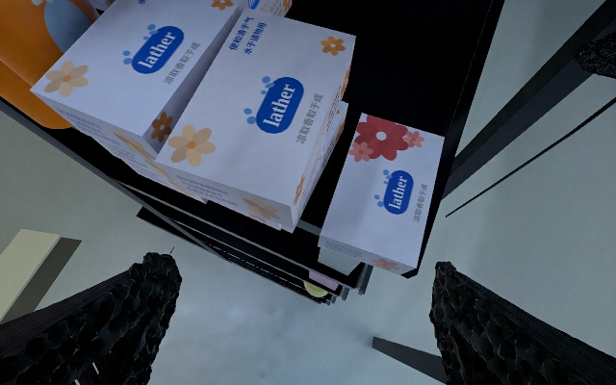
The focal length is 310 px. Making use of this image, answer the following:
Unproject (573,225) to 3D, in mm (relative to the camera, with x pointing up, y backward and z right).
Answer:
(-151, -1391, 1207)

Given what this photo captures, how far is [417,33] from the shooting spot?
29.4 centimetres

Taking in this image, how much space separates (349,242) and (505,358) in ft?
0.411

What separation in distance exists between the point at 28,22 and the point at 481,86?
1952mm

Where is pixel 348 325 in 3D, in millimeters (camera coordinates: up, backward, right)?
(-535, -1226, 164)

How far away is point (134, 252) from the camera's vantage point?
4.344 feet

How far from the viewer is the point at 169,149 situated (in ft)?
0.422

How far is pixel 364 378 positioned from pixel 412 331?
26.1cm

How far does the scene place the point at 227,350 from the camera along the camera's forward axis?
118.8 cm

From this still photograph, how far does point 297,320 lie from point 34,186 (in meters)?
1.374

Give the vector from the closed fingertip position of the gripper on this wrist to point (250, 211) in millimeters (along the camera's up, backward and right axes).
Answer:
(17, -50, -26)

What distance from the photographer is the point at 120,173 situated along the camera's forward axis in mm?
477

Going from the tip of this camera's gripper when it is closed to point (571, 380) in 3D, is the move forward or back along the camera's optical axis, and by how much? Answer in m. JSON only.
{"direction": "back", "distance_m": 0.053}

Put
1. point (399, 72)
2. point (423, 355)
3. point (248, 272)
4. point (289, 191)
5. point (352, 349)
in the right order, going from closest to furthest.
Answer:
point (289, 191)
point (399, 72)
point (423, 355)
point (352, 349)
point (248, 272)

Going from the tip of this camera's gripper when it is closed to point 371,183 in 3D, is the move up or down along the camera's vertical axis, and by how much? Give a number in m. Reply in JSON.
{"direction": "up", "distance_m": 0.033}

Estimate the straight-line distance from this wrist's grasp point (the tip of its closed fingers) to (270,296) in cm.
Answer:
124.2

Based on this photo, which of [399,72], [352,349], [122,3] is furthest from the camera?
[352,349]

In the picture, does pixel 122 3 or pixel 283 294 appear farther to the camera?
pixel 283 294

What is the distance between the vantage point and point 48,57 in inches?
6.21

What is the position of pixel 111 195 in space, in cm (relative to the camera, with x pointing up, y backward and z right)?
(-1.6, -142.0, -91.5)

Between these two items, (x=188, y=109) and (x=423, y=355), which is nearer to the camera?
(x=188, y=109)

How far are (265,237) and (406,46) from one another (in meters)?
0.298

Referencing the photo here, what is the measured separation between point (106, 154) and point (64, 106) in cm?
38.3

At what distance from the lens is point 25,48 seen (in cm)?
15.0

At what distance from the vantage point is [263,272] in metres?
1.027

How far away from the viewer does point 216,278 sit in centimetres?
128.8
